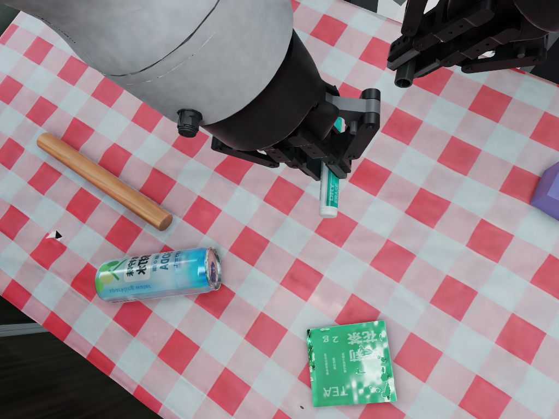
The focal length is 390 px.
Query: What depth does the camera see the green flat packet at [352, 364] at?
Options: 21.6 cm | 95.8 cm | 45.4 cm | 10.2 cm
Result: 45.4 cm
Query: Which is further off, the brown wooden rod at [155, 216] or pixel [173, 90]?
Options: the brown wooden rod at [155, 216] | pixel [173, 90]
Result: the brown wooden rod at [155, 216]
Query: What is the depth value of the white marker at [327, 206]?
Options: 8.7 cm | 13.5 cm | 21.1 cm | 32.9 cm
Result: 32.9 cm
